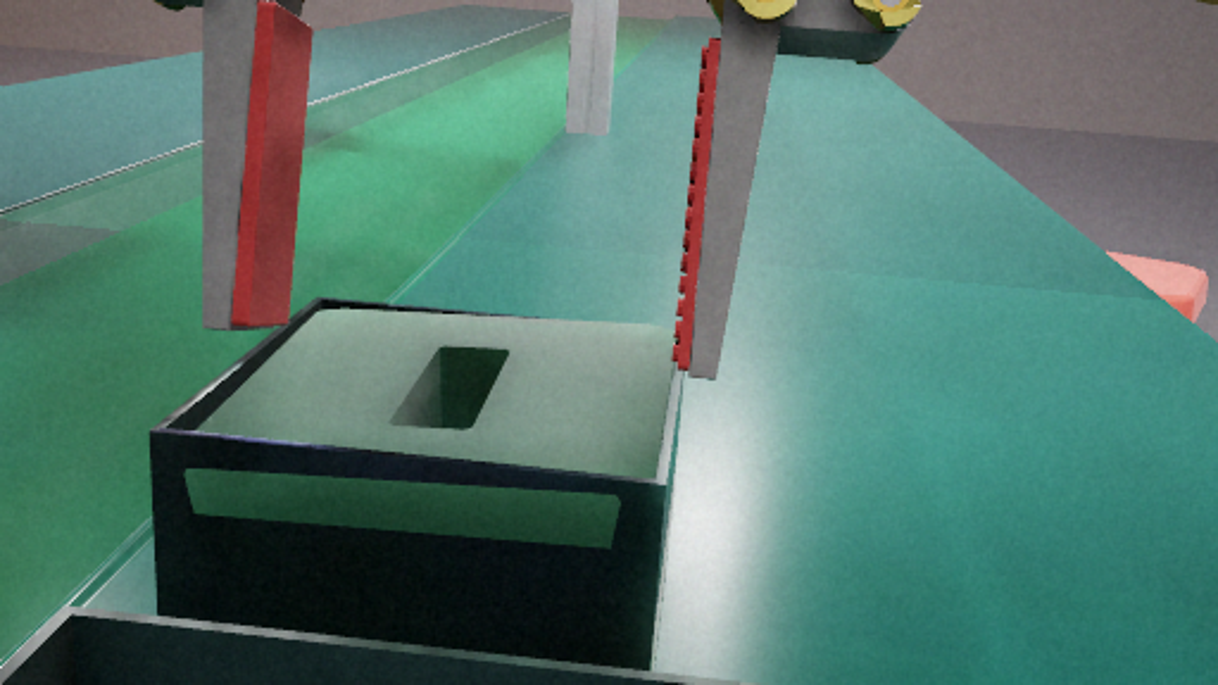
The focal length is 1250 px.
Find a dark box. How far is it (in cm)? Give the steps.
Pixel: (305, 586)
Opposite edges: (149, 444), (670, 503)
Span in the image = sqrt((670 - 149)^2 + (503 - 444)^2) = 524 px
Physical span: about 10.7 cm
Depth = focal length * physical span / span in the image = 1250 * 10.7 / 524 = 25.5 cm
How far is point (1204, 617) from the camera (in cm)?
36.5
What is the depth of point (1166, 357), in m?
0.62
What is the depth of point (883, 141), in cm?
131.0
